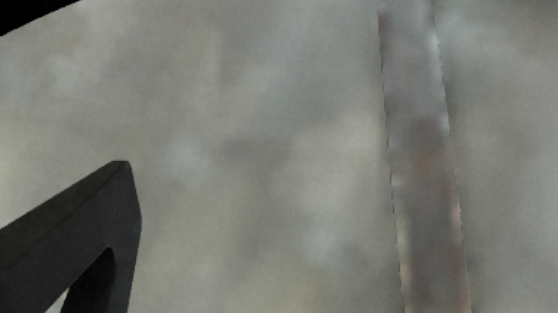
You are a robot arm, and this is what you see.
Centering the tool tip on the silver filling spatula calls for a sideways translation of 0.4 cm right.
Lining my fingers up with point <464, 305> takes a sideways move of 1.7 cm right.
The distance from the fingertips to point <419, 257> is 7.0 cm.
